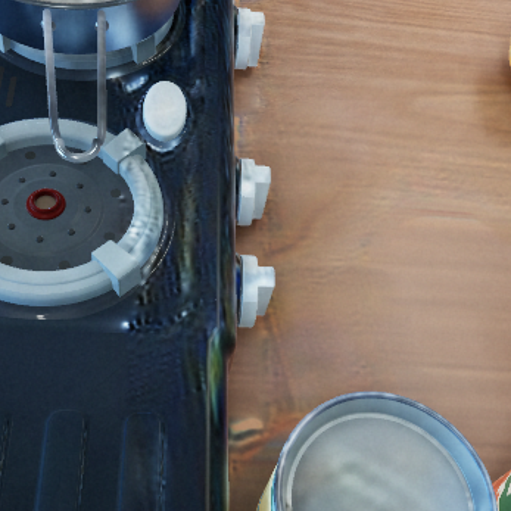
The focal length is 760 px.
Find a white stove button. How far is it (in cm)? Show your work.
Pixel: (170, 118)
Endpoints: (143, 111), (187, 111)
Size in the image = 187 − 143 = 44 px
Actual size ≈ 1.7 cm
Distance from the camera = focal length × actual size ÷ size in the image = 760 × 1.7 ÷ 44 = 29.4 cm
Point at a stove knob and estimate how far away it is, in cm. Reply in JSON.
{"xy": [262, 280], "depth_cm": 28.4}
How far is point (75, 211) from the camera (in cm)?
27.2
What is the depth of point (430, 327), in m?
0.319
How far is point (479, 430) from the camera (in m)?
0.297
